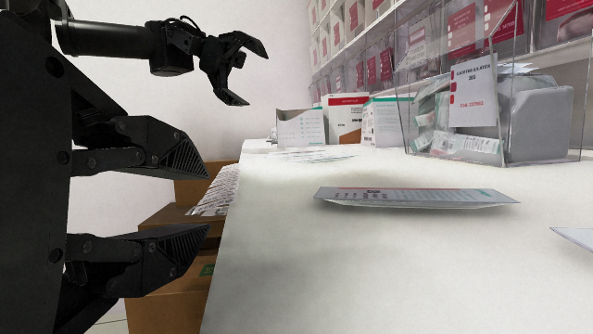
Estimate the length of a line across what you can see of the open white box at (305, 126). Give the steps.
Real size ≈ 14.2 cm
Opposite edges: (277, 127), (324, 126)
Apparent size = √((324 − 277)² + (127 − 126)²) = 47 px
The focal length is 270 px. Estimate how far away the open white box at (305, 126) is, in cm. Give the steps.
Distance = focal length × real size ÷ apparent size = 270 × 14.2 ÷ 47 = 81.6 cm
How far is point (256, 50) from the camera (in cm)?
55.5
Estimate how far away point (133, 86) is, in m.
1.623
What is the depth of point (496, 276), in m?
0.099
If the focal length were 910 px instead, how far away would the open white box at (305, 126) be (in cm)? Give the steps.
Distance = focal length × real size ÷ apparent size = 910 × 14.2 ÷ 47 = 274.9 cm
